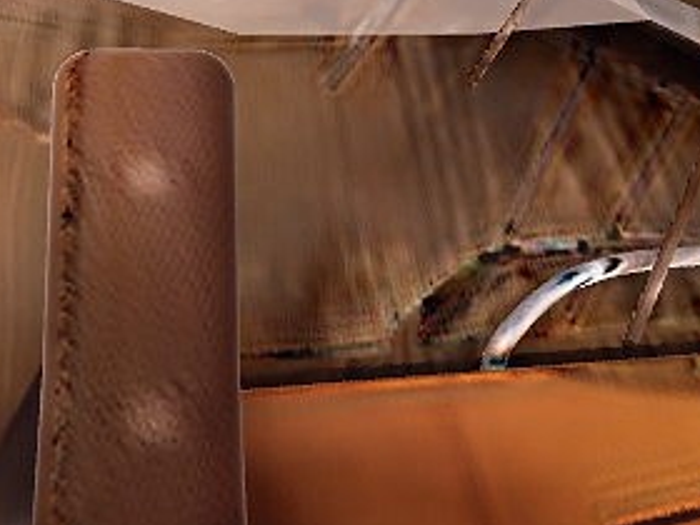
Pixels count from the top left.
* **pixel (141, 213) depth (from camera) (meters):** 0.08
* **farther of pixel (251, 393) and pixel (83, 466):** pixel (251, 393)
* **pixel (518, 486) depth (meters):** 0.14
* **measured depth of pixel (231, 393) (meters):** 0.08
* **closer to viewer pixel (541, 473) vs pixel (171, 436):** pixel (171, 436)
